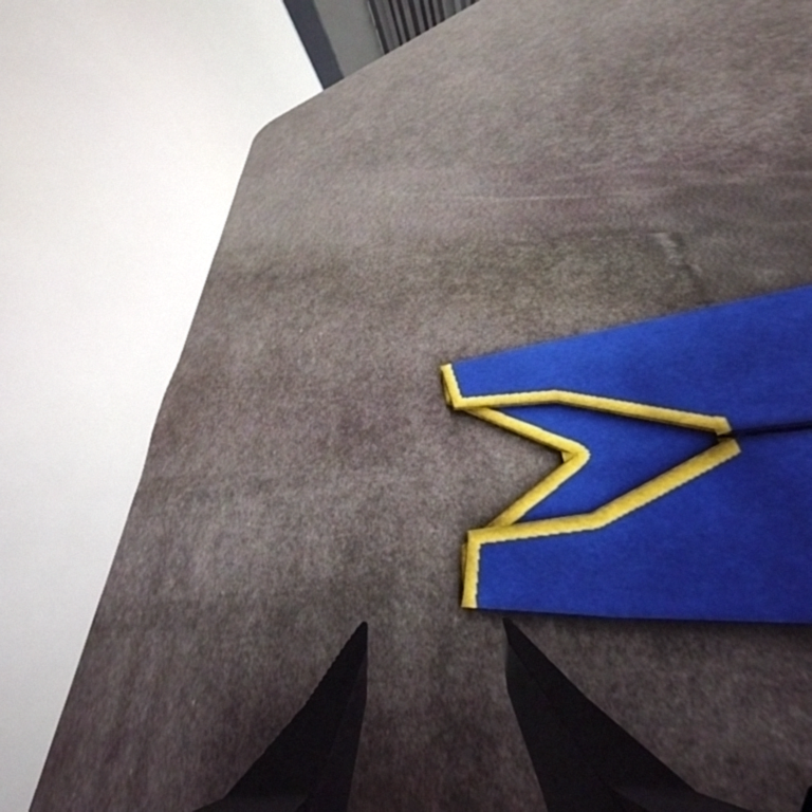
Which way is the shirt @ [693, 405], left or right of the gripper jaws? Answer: Right.
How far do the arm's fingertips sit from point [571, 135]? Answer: 432 millimeters.
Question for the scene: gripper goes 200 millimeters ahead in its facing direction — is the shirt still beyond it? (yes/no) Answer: No.
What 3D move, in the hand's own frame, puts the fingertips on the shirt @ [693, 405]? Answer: 150 millimeters right, 77 millimeters up and 67 millimeters forward.
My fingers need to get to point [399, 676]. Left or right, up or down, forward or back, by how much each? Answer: 14 millimeters left, 80 millimeters down and 59 millimeters forward.
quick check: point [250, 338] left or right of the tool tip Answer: Left.
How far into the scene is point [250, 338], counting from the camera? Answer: 364 millimeters.
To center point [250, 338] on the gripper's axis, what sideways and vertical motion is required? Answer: 194 millimeters left and 138 millimeters up.
